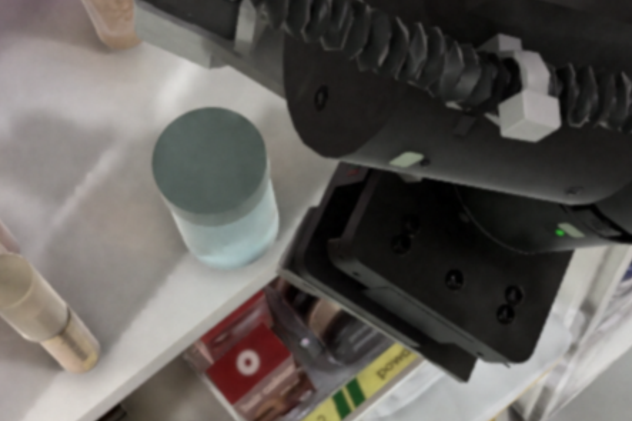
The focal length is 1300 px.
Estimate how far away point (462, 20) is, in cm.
21.1
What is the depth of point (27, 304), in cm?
42.8
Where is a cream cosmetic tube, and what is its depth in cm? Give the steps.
Pixel: (76, 346)
Edge pixels: (55, 358), (86, 328)
Size in the image = sqrt((86 - 55)**2 + (358 - 328)**2) = 43 px
Physical size ~ 1.7 cm
Distance = focal length * physical size / size in the image = 1300 * 1.7 / 43 = 51.4 cm
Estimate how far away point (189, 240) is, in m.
0.508
